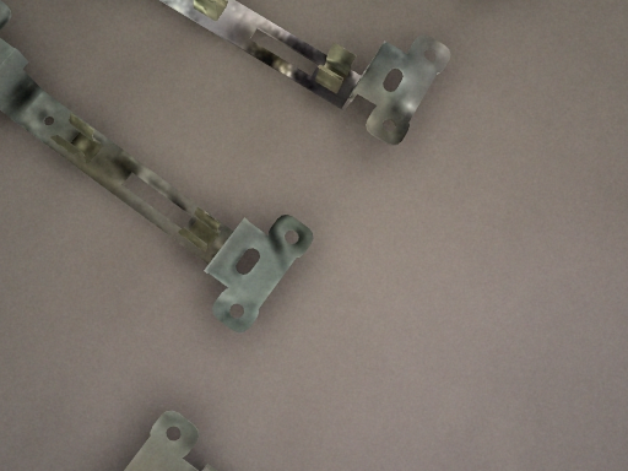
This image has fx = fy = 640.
- What's the camera's distance to the steel bracket at 7,95?
1: 6.7 cm 2: 10.4 cm 3: 4.2 cm 4: 16.4 cm
- 4
- So how far away from us is the point at 364,297 in this picture?
1: 9.7 cm 2: 18.1 cm 3: 33.5 cm 4: 5.2 cm
- 2
- Tell me if the point at 573,331 is nearer to the camera than 34 cm.
1: Yes 2: No
- 1
- Depth to the point at 204,160, please.
1: 36.2 cm 2: 18.1 cm
- 2
- Please tell me the depth of the point at 459,204 as seen from the camera.
1: 35.0 cm 2: 18.7 cm 3: 9.9 cm
- 2
